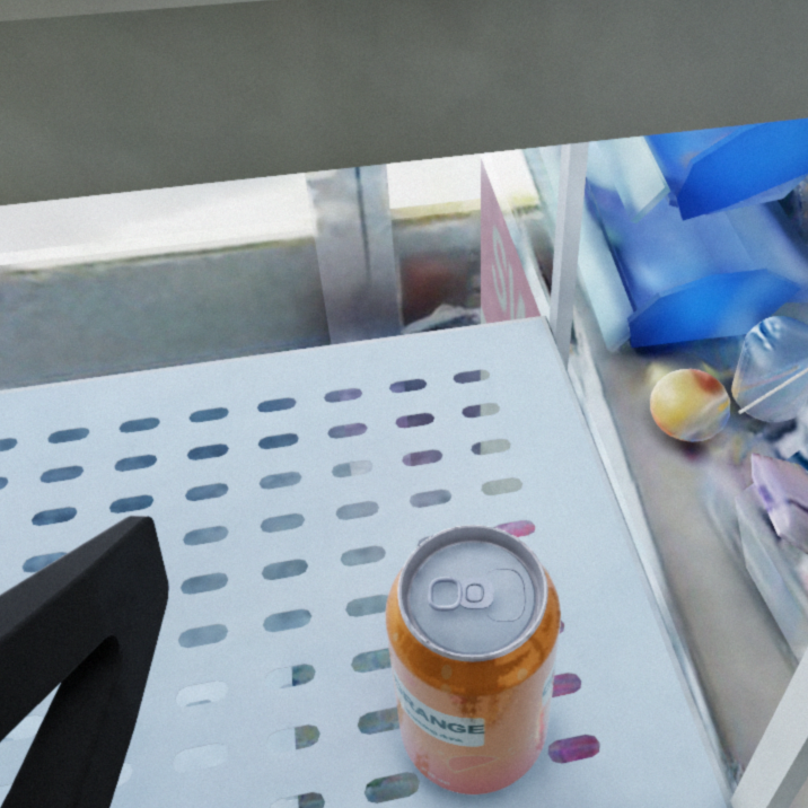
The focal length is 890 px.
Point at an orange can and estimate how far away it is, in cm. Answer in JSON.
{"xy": [483, 598], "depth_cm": 31.9}
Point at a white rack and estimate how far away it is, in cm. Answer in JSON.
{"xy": [339, 51], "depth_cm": 10.6}
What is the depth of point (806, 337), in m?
0.53
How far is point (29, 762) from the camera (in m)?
0.10
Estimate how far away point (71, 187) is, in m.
0.11
